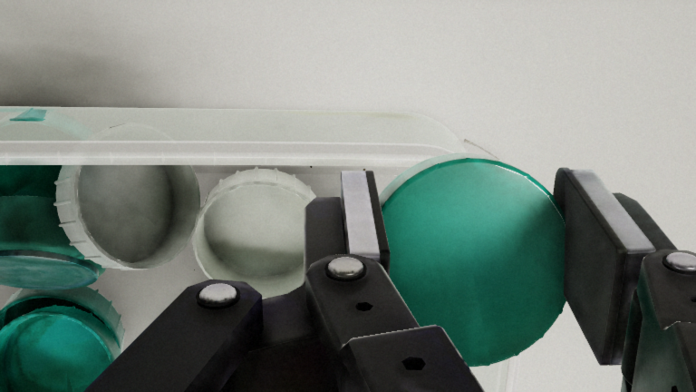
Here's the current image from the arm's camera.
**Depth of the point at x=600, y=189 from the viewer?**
It's about 153mm away.

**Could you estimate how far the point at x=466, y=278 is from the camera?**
I'd estimate 160mm.

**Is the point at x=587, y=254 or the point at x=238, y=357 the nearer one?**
It looks like the point at x=238, y=357 is nearer.

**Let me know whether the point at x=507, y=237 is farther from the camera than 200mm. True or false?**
false

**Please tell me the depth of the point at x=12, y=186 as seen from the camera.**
246mm from the camera.

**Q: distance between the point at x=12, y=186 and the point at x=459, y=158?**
Roughly 149mm in a straight line.

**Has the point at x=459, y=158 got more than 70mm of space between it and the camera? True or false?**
true

